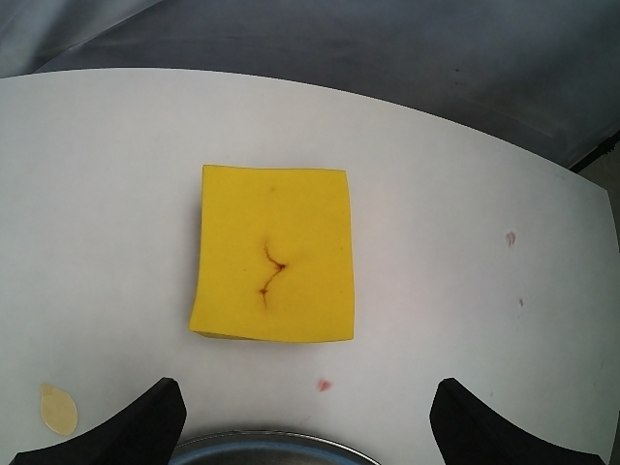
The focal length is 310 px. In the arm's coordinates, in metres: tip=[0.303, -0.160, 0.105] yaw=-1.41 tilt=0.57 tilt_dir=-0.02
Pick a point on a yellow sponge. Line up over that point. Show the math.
Yellow sponge: at (262, 250)
Where the gripper would land: (289, 368)
Gap right in the image ≈ -0.021 m
Gap up in the image ≈ 0.079 m
Image right, in the arm's axes = (cos(yaw), sin(yaw)) = (cos(-1.41), sin(-1.41)) = (0.160, -0.987)
Image up, in the arm's axes = (-sin(yaw), cos(yaw)) = (0.987, 0.160)
Move = gap right · image right + gap up · image up = -0.021 · (0.160, -0.987) + 0.079 · (0.987, 0.160) = (0.075, 0.033) m
New position = tip + move = (0.303, -0.160) + (0.075, 0.033) = (0.378, -0.127) m
Distance to move = √(0.075² + 0.033²) = 0.082 m
Lined up before the move (within 0.02 m)? 0.082 ≥ 0.02, so no
